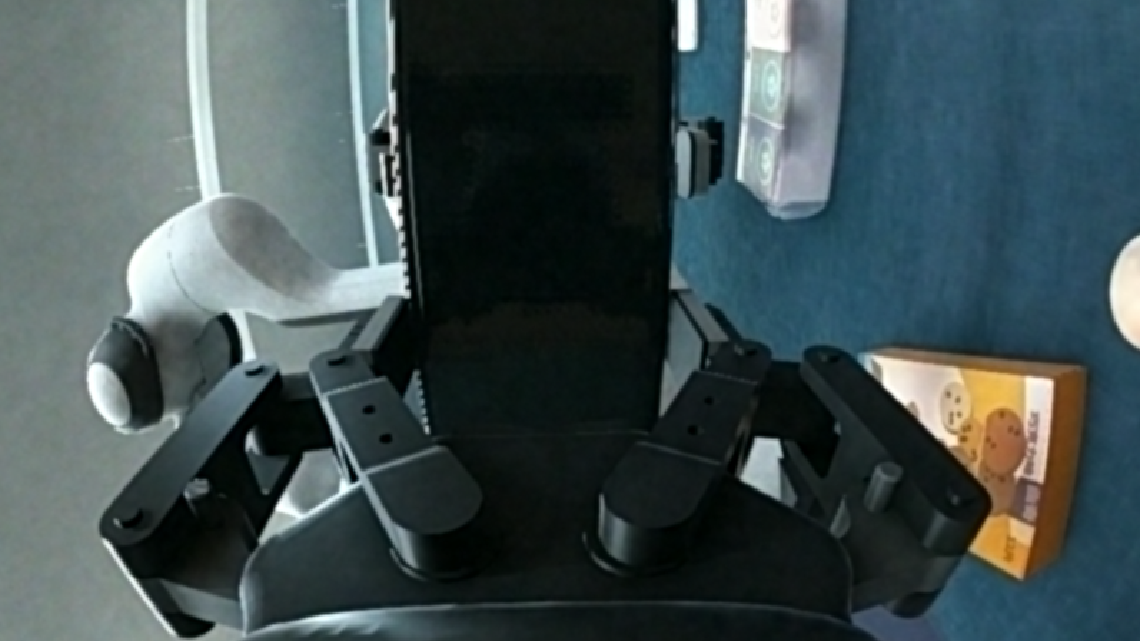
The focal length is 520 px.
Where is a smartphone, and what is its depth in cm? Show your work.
Location: (561, 294)
Edges: (395, 185), (677, 178)
Apparent size = sqrt((677 - 395)**2 + (185 - 178)**2) = 282 px
True size ~ 7.3 cm
Distance from the camera = focal length * true size / apparent size = 520 * 7.3 / 282 = 13.5 cm
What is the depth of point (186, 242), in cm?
37.7
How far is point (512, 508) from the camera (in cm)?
6.6
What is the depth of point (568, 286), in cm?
13.8
